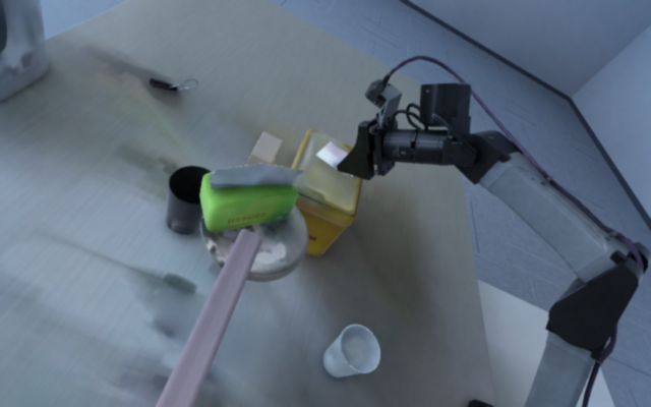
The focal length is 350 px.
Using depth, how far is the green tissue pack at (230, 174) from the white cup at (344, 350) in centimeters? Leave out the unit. 39.1
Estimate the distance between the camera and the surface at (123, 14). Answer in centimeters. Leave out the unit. 100.4
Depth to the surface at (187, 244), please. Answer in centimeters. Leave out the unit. 65.4
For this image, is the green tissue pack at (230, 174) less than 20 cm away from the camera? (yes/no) No.
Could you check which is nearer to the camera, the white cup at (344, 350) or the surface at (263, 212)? surface at (263, 212)
